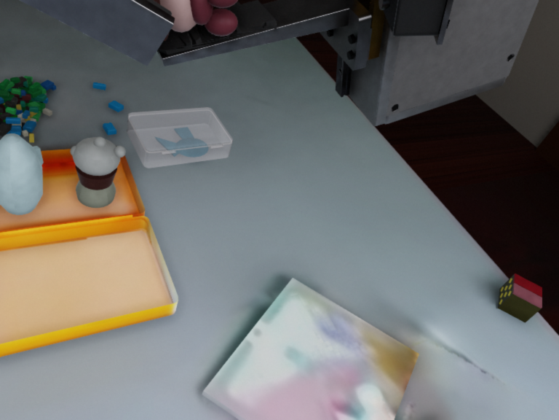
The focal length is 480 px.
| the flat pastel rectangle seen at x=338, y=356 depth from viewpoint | 38.2 cm |
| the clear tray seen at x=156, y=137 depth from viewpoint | 47.6 cm |
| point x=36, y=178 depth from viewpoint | 37.5 cm |
